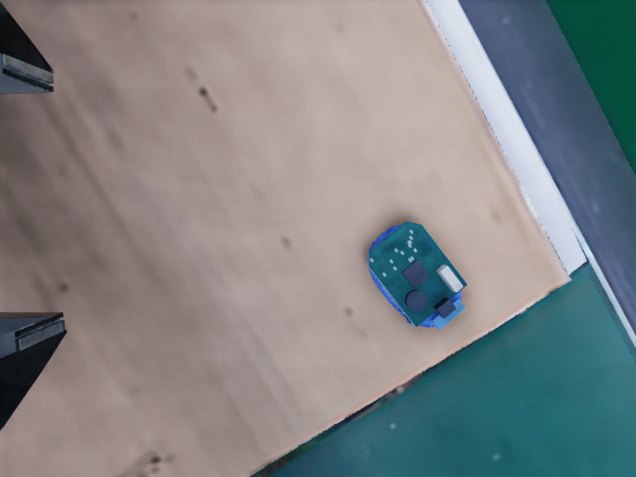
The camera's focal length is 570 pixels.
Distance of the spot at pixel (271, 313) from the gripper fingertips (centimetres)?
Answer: 11 cm.
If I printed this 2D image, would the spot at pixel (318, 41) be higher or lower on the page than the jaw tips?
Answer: Higher.
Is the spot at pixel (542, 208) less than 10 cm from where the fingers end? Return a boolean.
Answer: False
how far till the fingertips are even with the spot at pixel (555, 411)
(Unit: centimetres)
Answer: 12 cm.
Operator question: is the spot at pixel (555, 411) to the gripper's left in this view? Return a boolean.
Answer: False
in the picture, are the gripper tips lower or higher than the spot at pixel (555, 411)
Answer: Higher.
